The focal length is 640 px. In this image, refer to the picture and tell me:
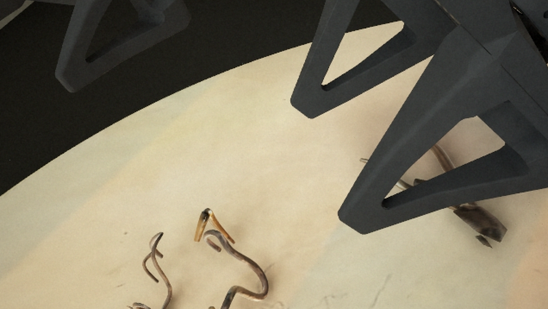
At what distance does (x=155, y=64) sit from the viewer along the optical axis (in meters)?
2.07

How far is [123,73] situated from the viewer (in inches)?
80.71

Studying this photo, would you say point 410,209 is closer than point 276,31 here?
Yes

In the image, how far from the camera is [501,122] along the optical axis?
19.9cm

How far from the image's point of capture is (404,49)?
28.5 centimetres

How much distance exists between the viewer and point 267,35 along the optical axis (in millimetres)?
2132

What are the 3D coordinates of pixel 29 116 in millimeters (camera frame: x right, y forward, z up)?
(-729, 1913, 114)

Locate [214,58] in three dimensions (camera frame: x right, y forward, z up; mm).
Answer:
(-192, 2054, 308)

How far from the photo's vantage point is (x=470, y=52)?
0.584 feet

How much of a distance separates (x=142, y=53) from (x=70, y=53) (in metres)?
1.90

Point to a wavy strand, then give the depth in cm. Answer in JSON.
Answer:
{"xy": [249, 295], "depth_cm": 31.3}

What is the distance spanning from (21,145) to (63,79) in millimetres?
1610

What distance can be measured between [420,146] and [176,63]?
1.92m

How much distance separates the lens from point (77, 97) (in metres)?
1.96

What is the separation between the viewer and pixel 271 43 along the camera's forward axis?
2.08m

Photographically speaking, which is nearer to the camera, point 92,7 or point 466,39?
point 466,39
